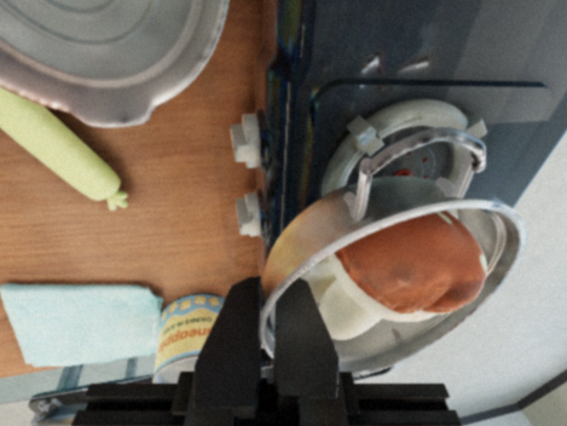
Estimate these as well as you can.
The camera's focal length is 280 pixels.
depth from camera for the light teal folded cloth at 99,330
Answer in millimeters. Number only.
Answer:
237
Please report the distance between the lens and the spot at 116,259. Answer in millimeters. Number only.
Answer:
204
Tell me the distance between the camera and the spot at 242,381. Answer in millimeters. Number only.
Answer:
72
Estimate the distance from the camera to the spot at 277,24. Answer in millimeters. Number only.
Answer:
110
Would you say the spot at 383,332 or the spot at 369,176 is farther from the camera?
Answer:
spot at 383,332
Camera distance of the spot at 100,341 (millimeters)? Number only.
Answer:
246
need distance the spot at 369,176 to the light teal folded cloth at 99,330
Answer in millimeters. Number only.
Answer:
266
